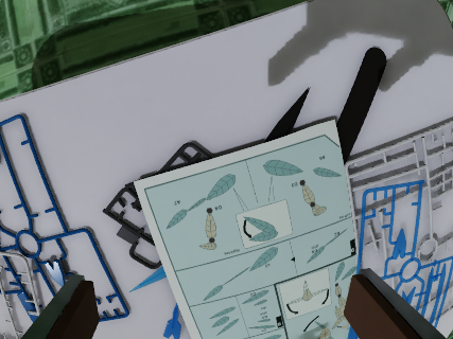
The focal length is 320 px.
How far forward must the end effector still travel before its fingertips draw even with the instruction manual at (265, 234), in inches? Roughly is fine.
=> About 5 inches.
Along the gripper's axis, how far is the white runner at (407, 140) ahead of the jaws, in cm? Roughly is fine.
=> About 13 centimeters.
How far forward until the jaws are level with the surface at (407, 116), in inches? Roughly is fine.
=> About 6 inches.
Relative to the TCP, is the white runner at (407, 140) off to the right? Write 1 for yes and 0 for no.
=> 1
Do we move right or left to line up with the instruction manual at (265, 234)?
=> Right.
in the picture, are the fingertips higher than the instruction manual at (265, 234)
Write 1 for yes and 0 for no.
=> 0.
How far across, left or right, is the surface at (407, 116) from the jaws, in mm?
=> Right: 160 millimeters.
